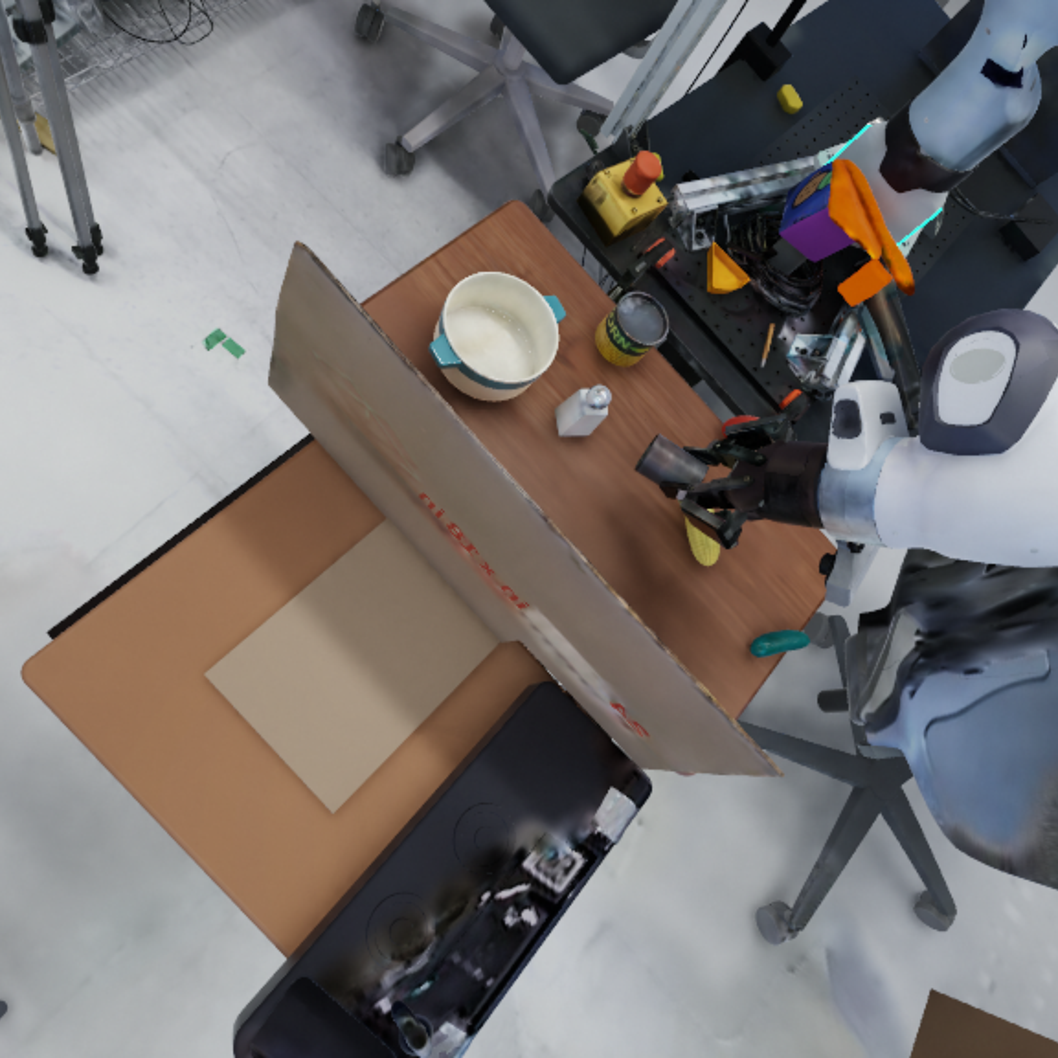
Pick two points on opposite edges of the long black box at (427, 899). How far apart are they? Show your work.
True size ≈ 18.3 cm
Opposite edges: (378, 856), (517, 978)
Size in pixels = √((517 − 378)² + (978 − 856)²) = 185 px
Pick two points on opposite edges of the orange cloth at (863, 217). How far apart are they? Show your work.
True size ≈ 16.0 cm
Opposite edges: (853, 163), (877, 291)
Size in pixels = √((877 − 853)² + (291 − 163)²) = 130 px
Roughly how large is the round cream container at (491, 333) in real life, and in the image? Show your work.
True size ≈ 13.3 cm
Opposite edges: (468, 394), (522, 281)
Size in pixels = √((522 − 468)² + (394 − 281)²) = 125 px
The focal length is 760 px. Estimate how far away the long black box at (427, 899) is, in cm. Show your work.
Depth = focal length × true size / size in pixels = 760 × 18.3 / 185 = 75.2 cm
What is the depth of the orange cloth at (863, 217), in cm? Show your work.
Depth = focal length × true size / size in pixels = 760 × 16.0 / 130 = 93.5 cm
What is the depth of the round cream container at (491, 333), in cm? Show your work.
Depth = focal length × true size / size in pixels = 760 × 13.3 / 125 = 80.9 cm
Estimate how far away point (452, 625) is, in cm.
86.9
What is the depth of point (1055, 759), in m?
0.977
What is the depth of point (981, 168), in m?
1.304
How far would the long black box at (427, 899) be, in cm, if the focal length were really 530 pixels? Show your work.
Depth = focal length × true size / size in pixels = 530 × 18.3 / 185 = 52.4 cm
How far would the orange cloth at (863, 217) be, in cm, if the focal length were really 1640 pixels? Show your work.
Depth = focal length × true size / size in pixels = 1640 × 16.0 / 130 = 201.8 cm
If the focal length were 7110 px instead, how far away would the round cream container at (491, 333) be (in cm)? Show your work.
Depth = focal length × true size / size in pixels = 7110 × 13.3 / 125 = 756.5 cm
